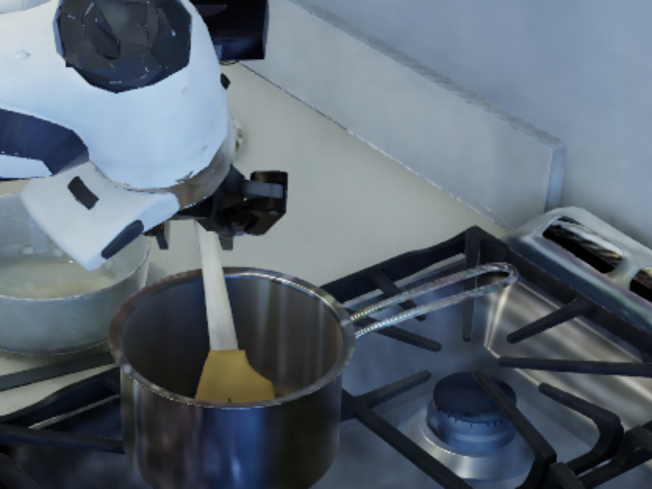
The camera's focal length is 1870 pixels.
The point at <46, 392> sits 1.47 meters from the camera.
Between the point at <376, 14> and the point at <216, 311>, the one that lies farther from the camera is the point at <376, 14>.
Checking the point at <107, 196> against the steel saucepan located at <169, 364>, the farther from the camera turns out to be the steel saucepan located at <169, 364>.
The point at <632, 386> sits 1.52 meters from the camera.
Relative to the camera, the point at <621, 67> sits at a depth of 1.57 meters.
